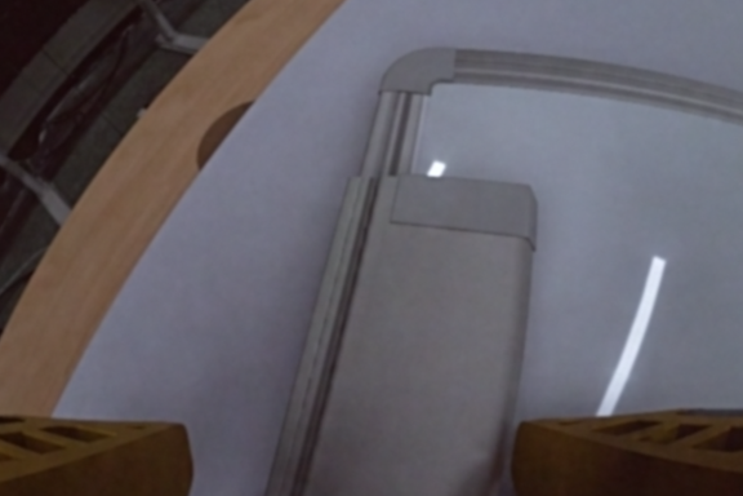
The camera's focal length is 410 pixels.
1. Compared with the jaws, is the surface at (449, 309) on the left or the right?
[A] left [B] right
B
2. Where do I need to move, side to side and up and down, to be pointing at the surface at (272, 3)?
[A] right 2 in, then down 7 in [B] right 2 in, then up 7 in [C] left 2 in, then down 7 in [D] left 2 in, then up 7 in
D
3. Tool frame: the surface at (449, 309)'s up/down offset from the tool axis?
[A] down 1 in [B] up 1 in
B
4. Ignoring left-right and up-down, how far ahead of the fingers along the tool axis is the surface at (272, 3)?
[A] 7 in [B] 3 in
A
